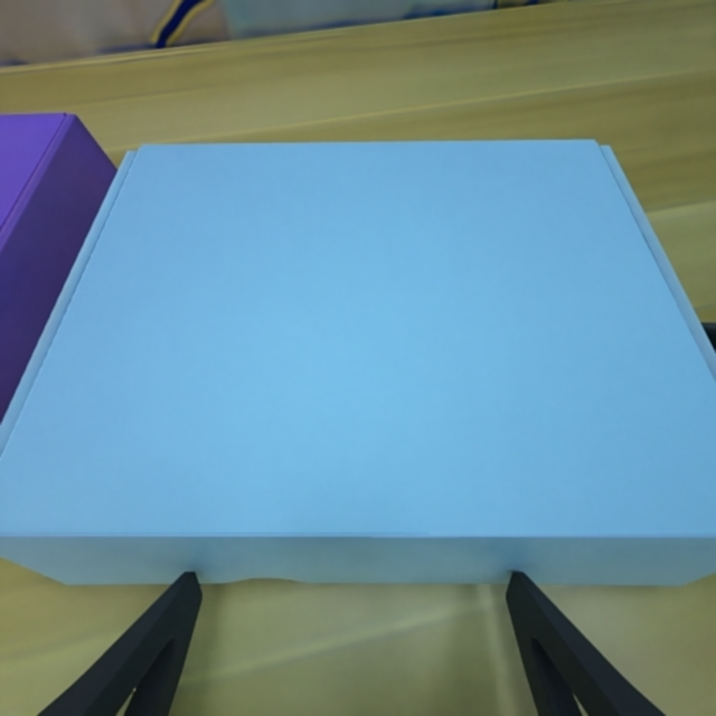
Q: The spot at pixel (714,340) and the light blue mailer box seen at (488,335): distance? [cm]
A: 8.5 centimetres
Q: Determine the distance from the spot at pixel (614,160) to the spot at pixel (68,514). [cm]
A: 23.8 centimetres
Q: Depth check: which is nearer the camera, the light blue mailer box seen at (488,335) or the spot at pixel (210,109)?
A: the light blue mailer box seen at (488,335)
